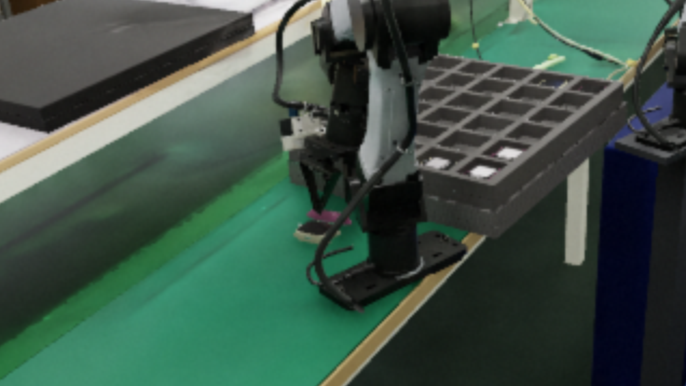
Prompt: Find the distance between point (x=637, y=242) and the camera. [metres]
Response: I'd say 1.83 m.

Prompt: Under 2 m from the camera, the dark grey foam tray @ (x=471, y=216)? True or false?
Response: True.

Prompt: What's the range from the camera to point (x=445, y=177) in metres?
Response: Maybe 1.34 m.

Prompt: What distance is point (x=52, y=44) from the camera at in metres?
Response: 1.31 m from the camera.

